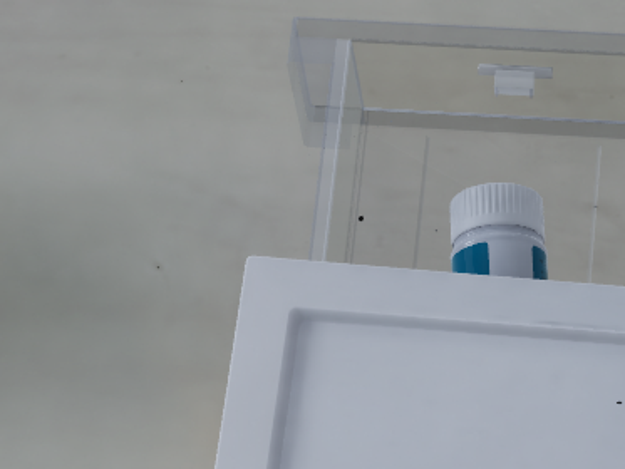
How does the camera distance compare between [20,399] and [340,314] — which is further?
[20,399]

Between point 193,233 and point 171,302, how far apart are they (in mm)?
35

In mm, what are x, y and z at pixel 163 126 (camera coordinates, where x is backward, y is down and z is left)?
(-1479, -49, 68)

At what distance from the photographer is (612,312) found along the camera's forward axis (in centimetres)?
116.1

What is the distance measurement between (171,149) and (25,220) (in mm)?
73

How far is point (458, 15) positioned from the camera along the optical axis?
4.892ft

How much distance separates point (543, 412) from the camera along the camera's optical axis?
1150 mm

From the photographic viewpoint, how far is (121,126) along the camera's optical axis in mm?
1481

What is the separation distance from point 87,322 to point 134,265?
0.034 m

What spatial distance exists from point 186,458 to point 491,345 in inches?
10.89

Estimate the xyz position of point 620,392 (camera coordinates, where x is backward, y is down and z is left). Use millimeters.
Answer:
(-1151, 56, -110)

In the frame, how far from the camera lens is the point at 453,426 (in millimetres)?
1151

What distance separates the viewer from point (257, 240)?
1.450 meters

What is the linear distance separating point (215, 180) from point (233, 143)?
0.020 m

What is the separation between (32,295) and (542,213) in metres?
0.299

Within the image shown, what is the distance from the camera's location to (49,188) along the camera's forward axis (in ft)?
4.824

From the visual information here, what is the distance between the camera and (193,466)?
55.29 inches

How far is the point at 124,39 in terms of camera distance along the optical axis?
1501 mm

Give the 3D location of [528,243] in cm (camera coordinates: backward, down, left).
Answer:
(-122.5, 0.3, -8.2)
